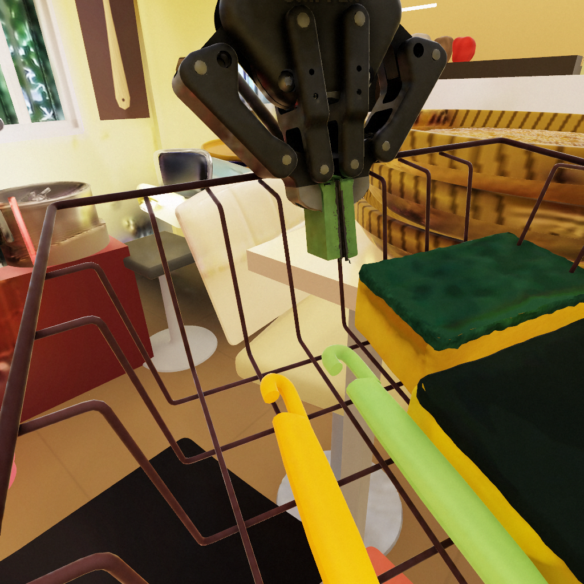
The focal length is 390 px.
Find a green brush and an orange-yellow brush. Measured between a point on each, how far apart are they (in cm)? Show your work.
Green brush: at (457, 500), depth ≈ 11.1 cm
Orange-yellow brush: at (330, 518), depth ≈ 11.1 cm
Gap in the image plane ≈ 3.7 cm
Depth gap = 11.1 − 11.1 = 0.0 cm
Total distance = √(gap in the image plane² + depth gap²) = √(3.7² + 0.0²) = 3.7 cm
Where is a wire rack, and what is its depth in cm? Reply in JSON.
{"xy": [10, 431], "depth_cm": 7.3}
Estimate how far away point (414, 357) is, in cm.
16.9
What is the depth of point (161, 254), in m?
0.168
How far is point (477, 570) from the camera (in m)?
0.101
